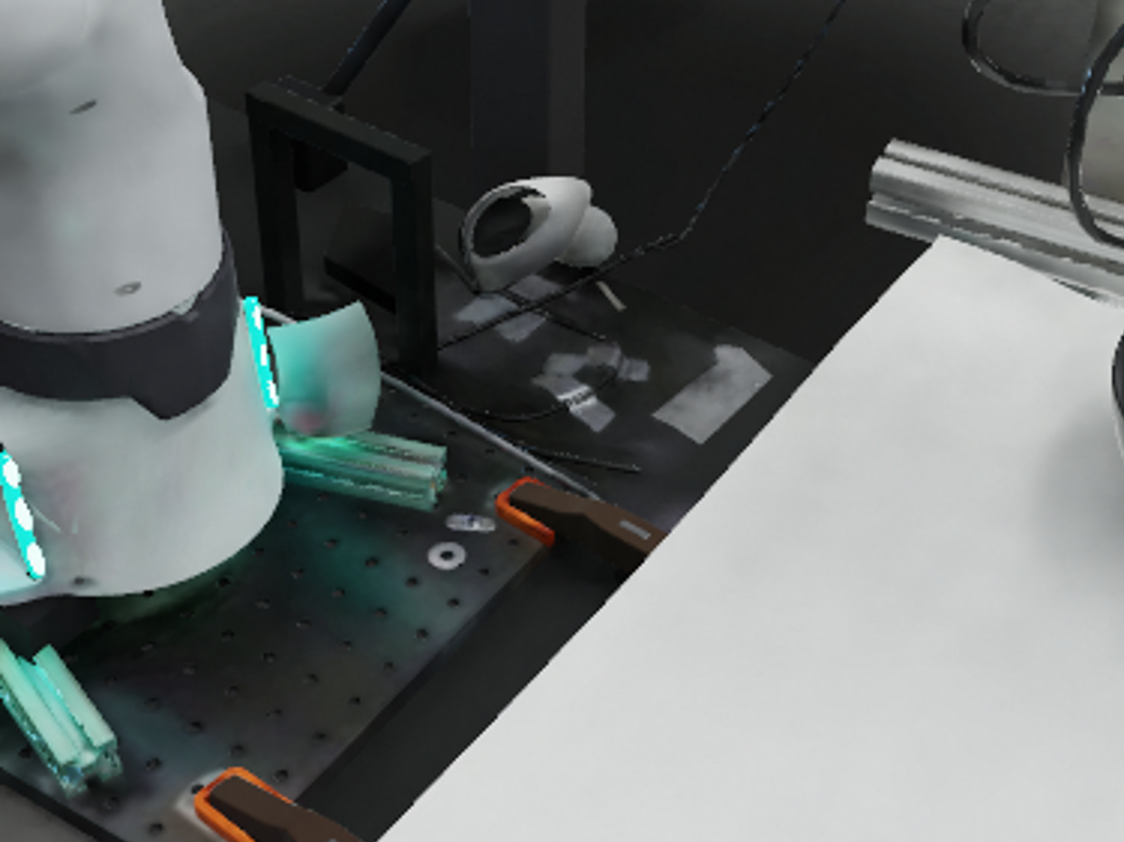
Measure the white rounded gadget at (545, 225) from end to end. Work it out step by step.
Physical size ≈ 9.1 cm
Edge pixels: (458, 247), (602, 212)
Apparent size = √((602 - 458)² + (247 - 212)²) = 148 px
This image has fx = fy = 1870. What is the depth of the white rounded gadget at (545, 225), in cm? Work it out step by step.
Distance from the camera = focal length × physical size / apparent size = 1870 × 9.1 / 148 = 115.0 cm
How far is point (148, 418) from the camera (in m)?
0.825
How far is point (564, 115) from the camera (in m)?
1.563
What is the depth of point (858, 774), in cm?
77.2
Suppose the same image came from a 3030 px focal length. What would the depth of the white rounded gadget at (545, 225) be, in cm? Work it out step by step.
Distance from the camera = focal length × physical size / apparent size = 3030 × 9.1 / 148 = 186.3 cm
